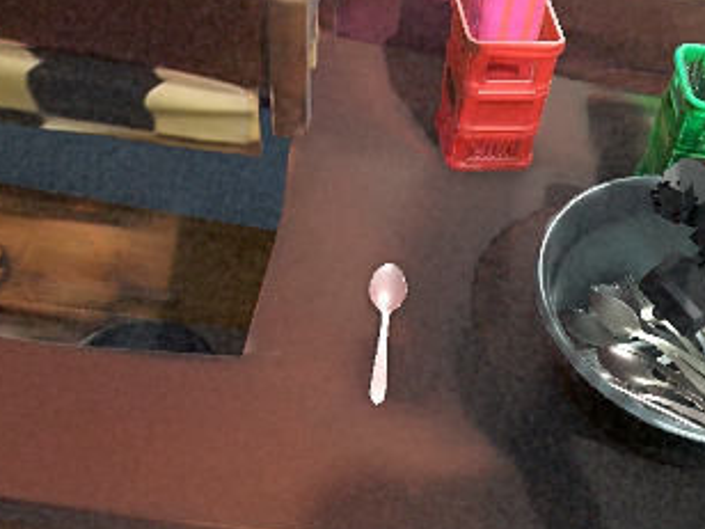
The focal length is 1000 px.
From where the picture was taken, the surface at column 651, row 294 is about 30.4 inches away.
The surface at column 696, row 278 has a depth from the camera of 30.4 inches.
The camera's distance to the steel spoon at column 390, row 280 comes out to 38.8 inches.
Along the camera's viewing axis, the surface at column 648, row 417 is 29.8 inches out.
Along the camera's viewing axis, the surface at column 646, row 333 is 37.8 inches out.
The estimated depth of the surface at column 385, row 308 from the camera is 37.8 inches.
